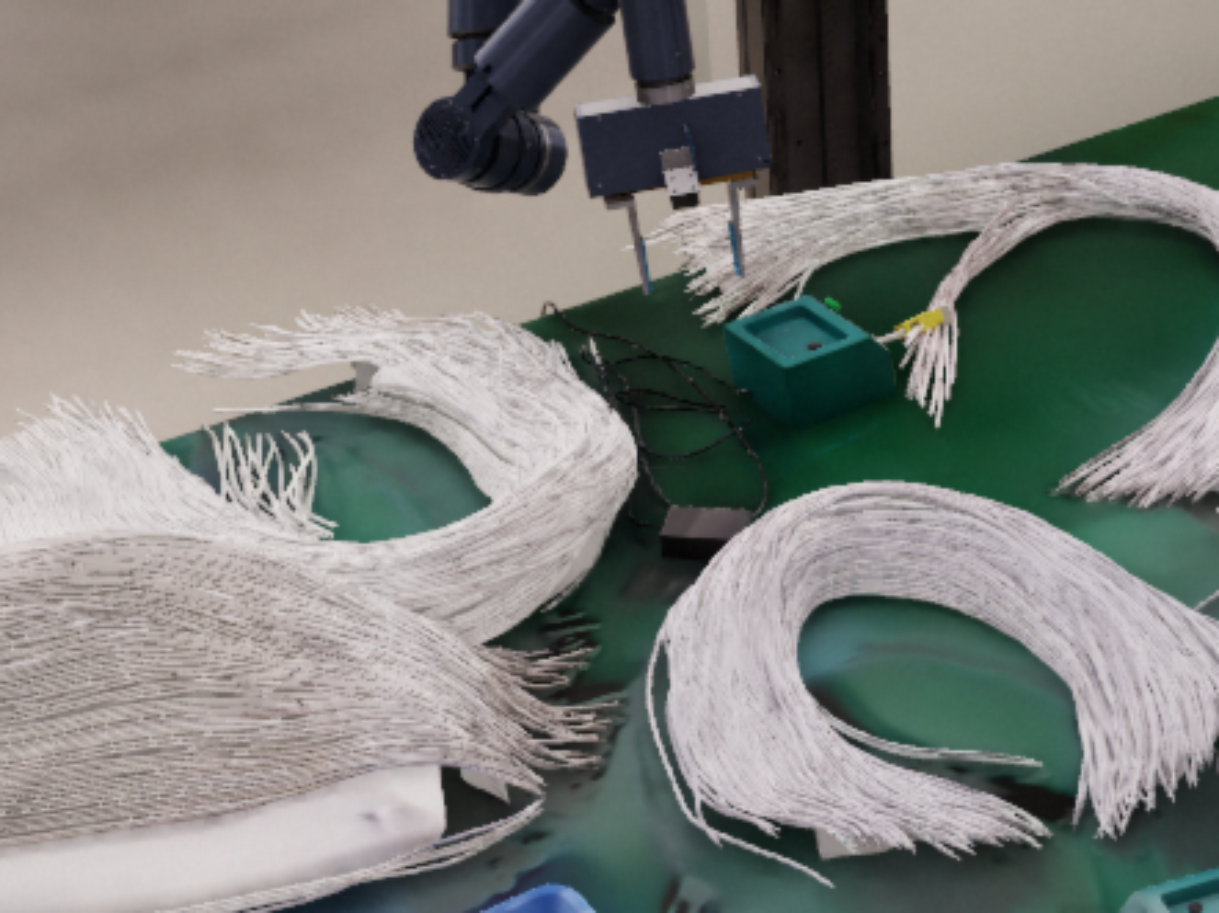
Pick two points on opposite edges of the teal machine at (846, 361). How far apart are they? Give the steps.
Real size ≈ 10.6 cm
Opposite edges: (824, 298), (863, 406)
Apparent size = √((863 − 824)² + (406 − 298)²) = 115 px
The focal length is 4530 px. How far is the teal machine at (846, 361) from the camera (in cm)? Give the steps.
Depth = focal length × real size ÷ apparent size = 4530 × 10.6 ÷ 115 = 417.5 cm
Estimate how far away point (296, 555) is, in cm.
374.8
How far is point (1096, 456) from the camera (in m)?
3.91
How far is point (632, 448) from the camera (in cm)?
387.9
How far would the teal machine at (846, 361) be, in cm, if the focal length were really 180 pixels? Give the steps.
Depth = focal length × real size ÷ apparent size = 180 × 10.6 ÷ 115 = 16.6 cm
